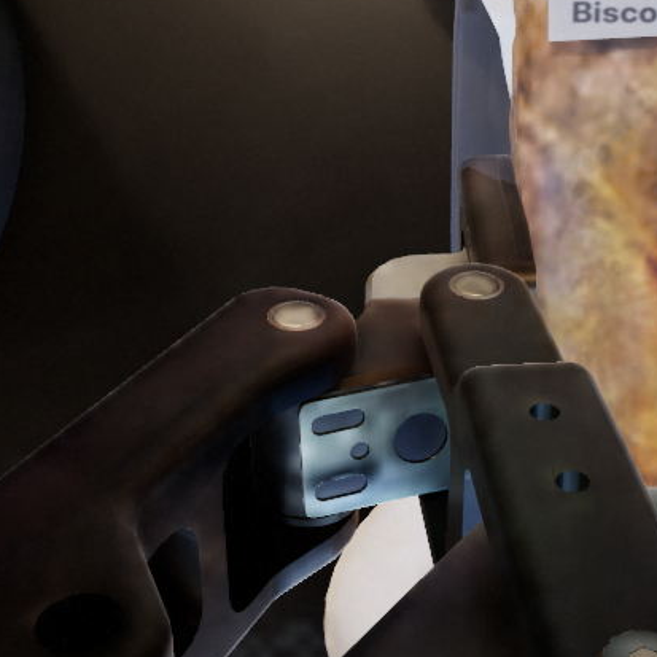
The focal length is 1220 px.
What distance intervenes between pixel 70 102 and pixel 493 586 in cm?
23.7

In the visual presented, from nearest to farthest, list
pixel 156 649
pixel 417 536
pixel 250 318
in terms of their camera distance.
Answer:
pixel 156 649 < pixel 250 318 < pixel 417 536

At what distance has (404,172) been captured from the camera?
0.292 m

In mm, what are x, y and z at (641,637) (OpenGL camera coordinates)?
(19, -19, -75)

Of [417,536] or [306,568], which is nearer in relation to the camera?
[306,568]

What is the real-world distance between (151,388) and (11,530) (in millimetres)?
20

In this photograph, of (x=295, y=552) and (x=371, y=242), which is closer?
(x=295, y=552)

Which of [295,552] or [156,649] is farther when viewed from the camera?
[295,552]

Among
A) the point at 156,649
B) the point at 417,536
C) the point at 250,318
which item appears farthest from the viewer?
the point at 417,536

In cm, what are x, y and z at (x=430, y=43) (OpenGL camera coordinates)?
(2.4, 6.8, -28.6)

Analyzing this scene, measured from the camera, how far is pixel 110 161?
302 mm

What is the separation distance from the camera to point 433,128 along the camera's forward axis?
0.289m

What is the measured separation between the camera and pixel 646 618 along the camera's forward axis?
0.077m

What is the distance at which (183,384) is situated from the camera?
4.32 inches

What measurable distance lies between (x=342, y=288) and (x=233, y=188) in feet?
0.119

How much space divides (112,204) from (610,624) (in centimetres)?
24.3

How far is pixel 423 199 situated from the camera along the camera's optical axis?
293 mm

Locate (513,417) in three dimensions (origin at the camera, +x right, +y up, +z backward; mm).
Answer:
(15, -7, -96)

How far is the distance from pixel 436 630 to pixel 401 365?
40 mm

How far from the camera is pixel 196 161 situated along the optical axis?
299 millimetres

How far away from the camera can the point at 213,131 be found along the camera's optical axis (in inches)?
11.71

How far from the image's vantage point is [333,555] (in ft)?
0.417
